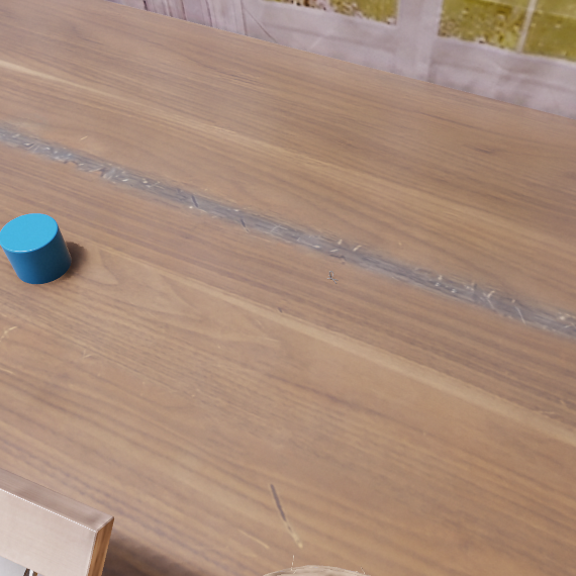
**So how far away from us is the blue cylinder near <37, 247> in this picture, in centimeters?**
39.4cm

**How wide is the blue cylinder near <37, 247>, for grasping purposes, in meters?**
0.039m

